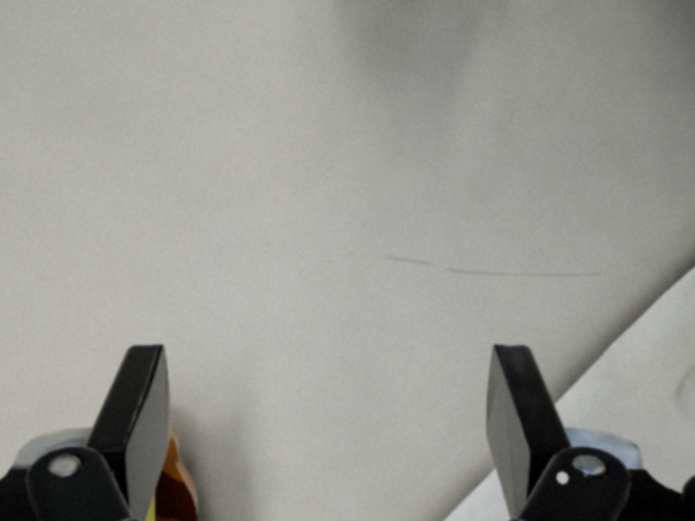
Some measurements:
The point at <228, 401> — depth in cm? 31.4
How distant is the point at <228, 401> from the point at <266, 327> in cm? 2.9
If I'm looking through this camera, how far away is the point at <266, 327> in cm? 31.0
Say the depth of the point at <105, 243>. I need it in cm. 30.1
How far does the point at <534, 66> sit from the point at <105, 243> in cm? 14.8
